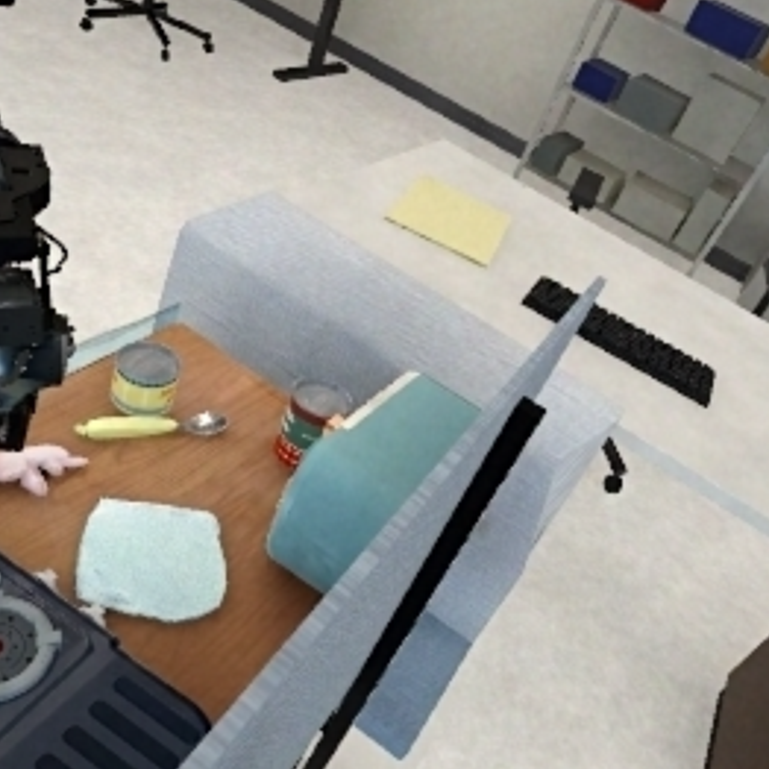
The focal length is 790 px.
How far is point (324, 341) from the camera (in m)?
1.002
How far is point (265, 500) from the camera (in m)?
0.799
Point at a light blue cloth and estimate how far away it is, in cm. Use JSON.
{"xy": [189, 567], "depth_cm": 69.8}
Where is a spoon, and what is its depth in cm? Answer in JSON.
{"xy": [203, 421], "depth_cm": 85.0}
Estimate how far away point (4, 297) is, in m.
0.518
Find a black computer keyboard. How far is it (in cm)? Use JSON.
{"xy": [691, 383], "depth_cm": 133.5}
